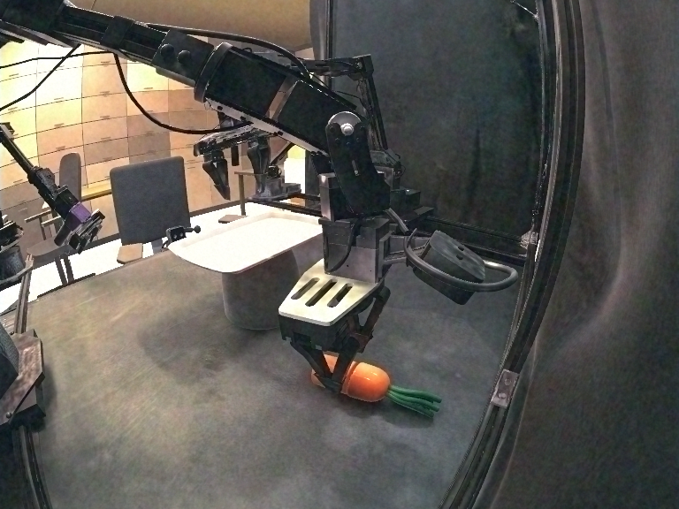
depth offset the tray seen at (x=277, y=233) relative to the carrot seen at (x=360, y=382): 155 millimetres
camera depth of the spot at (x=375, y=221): 226 millimetres
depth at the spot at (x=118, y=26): 112 millimetres
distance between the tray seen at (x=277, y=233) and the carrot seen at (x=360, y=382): 244 millimetres
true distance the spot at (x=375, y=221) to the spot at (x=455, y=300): 84 millimetres
